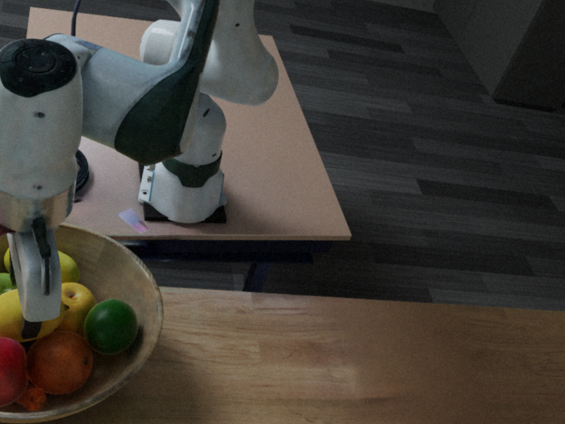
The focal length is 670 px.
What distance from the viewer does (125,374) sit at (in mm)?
805

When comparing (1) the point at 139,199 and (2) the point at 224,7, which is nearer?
(2) the point at 224,7

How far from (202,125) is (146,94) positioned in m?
0.59

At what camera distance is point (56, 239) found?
3.108 ft

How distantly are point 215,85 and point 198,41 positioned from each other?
18.32 inches

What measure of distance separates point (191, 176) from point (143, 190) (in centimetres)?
15.1

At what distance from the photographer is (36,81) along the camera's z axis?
57.9cm

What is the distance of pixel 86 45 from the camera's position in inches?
26.95

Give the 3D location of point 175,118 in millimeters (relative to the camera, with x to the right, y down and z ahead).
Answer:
(-107, -94, 671)

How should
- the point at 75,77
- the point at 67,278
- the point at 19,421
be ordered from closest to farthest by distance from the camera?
1. the point at 75,77
2. the point at 19,421
3. the point at 67,278

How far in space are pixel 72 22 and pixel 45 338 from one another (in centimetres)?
38.9

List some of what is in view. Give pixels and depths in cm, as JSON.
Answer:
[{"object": "orange fruit", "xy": [54, 359], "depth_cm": 79.7}, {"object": "green lemon", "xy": [116, 332], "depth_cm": 83.0}]

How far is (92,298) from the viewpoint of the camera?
0.89 metres

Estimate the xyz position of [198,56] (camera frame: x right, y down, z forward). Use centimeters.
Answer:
(-8.9, -16.5, 71.0)

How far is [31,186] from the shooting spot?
642 mm

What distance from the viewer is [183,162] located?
1.30 m

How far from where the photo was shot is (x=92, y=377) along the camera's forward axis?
864mm

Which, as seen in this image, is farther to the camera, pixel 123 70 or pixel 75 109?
pixel 123 70
